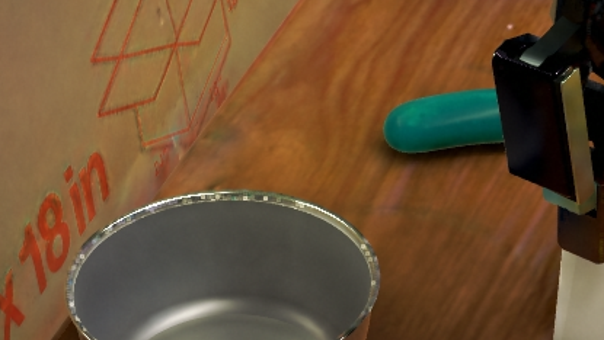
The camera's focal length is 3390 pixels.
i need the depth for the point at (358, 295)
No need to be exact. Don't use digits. one hundred thirty centimetres
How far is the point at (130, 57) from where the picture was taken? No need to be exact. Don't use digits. one hundred forty-four centimetres
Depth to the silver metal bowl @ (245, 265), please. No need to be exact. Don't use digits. one hundred thirty-three centimetres
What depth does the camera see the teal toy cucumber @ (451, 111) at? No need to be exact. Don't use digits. one hundred forty-one centimetres
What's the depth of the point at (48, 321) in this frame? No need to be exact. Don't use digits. one hundred thirty-eight centimetres
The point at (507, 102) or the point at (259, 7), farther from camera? the point at (259, 7)
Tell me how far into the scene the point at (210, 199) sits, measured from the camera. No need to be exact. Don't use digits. one hundred thirty-two centimetres
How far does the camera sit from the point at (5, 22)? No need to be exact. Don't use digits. one hundred thirty-four centimetres
